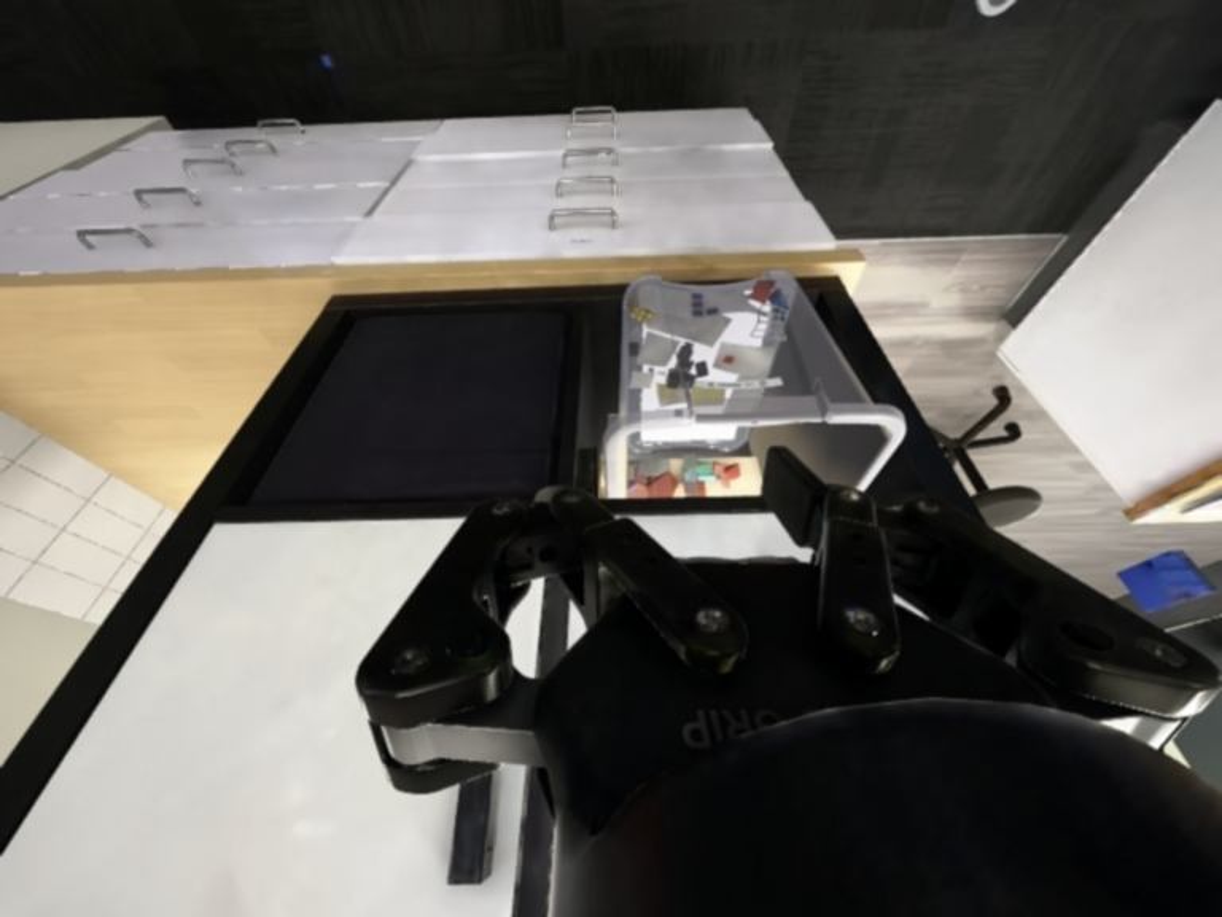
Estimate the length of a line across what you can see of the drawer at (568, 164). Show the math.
Physical size ≈ 78.3 cm
Edge pixels: (406, 170), (779, 157)
Apparent size = √((779 − 406)² + (170 − 157)²) = 373 px
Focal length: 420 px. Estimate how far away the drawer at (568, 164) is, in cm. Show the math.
Distance from the camera = focal length × physical size ÷ apparent size = 420 × 78.3 ÷ 373 = 88.2 cm
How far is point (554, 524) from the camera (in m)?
0.114
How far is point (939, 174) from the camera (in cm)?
128.7
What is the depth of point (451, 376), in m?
0.542
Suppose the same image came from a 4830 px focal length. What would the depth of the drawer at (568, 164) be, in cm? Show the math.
Distance from the camera = focal length × physical size ÷ apparent size = 4830 × 78.3 ÷ 373 = 1013.9 cm
